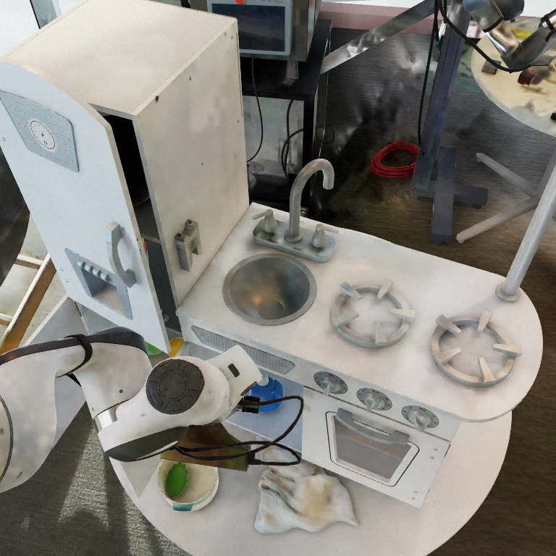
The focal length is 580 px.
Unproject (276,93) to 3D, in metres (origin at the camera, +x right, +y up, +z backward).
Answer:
(-0.004, 0.733, -2.306)

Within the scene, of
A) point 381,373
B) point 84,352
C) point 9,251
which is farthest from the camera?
point 9,251

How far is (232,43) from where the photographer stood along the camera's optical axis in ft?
2.90

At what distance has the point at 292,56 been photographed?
2262 millimetres

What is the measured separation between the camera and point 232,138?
990 mm

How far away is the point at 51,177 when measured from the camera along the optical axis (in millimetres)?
836

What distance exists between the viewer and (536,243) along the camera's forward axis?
2.948ft

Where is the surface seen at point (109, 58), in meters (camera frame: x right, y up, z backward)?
(-0.233, 0.305, -0.803)

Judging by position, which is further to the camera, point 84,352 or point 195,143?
point 195,143

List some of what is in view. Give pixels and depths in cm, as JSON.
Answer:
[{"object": "sink basin", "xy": [259, 289], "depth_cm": 108.6}, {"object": "green toy vegetable", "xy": [176, 479], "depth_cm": 122.7}, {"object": "white toy kitchen", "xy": [179, 71], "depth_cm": 77.8}]

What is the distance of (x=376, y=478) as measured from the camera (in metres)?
1.13

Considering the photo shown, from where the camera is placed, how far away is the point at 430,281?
1.03 metres

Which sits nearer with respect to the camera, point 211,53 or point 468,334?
point 211,53

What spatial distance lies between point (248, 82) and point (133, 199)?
1592 millimetres

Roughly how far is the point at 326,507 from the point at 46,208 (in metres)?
0.79

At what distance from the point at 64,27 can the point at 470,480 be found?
1159 millimetres

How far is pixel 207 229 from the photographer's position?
3.307ft

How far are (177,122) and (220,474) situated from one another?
792 millimetres
